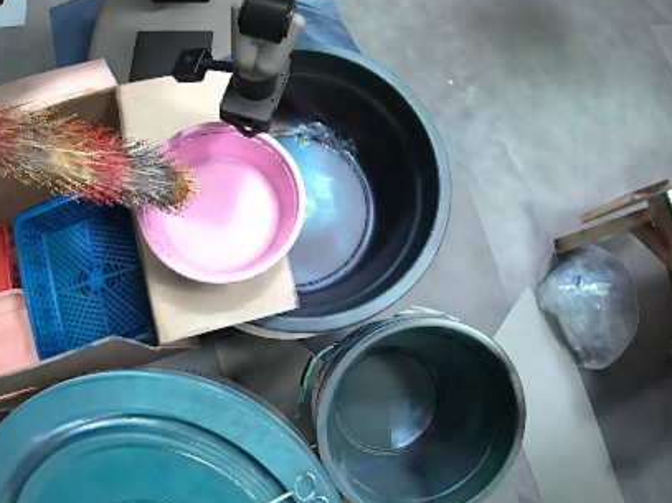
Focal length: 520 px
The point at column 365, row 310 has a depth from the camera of 0.831 meters.
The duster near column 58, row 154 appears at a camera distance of 0.444 meters.
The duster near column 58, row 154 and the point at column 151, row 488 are 0.373 meters apart.
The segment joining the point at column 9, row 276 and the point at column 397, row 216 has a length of 0.961 meters.
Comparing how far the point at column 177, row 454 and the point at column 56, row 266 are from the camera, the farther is the point at column 56, row 266.
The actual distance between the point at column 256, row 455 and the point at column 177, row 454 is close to 0.090 meters.
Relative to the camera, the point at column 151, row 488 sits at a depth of 0.525 meters.
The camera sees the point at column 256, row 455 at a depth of 0.551 meters.
